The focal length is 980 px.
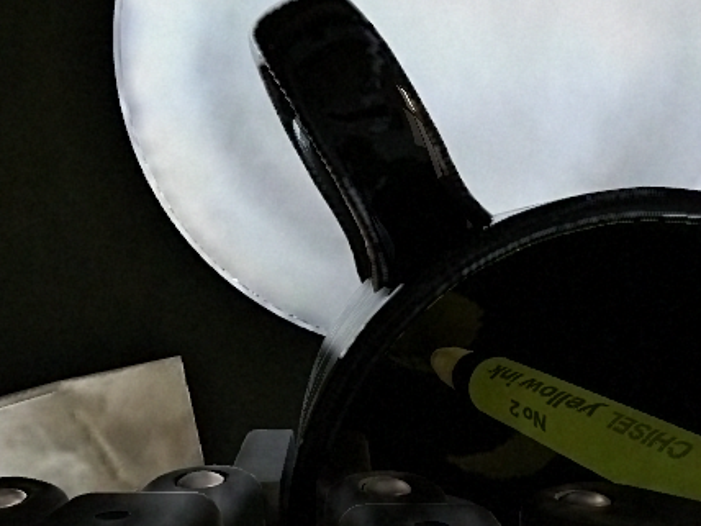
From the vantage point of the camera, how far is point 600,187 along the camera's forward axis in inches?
12.00

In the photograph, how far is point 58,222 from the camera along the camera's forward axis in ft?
1.017

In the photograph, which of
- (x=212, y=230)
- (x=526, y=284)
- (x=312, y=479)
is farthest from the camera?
(x=212, y=230)

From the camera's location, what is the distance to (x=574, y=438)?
18.6cm

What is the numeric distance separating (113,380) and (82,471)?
2.9 cm

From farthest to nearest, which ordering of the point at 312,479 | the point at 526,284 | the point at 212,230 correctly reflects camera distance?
the point at 212,230
the point at 526,284
the point at 312,479

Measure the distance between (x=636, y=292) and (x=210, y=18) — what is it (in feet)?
0.547

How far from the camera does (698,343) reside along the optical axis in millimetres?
189

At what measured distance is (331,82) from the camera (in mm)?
128

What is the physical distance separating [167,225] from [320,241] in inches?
1.93

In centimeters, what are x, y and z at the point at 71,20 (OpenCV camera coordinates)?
(-8.9, -7.7, 31.0)

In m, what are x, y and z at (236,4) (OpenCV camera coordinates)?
(-0.036, -0.081, 0.306)

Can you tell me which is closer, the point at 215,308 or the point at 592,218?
the point at 592,218

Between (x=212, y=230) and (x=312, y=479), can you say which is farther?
(x=212, y=230)

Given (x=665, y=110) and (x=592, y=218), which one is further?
(x=665, y=110)

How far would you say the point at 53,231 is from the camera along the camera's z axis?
1.017 feet

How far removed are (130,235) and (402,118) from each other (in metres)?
0.198

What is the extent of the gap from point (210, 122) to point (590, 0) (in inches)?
4.88

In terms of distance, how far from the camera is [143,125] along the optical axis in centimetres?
29.8

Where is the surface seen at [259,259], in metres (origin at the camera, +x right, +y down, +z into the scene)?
(-0.028, -0.001, 0.300)

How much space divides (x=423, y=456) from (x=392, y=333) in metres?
0.154

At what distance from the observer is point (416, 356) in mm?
265

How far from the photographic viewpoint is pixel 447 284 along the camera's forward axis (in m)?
0.115
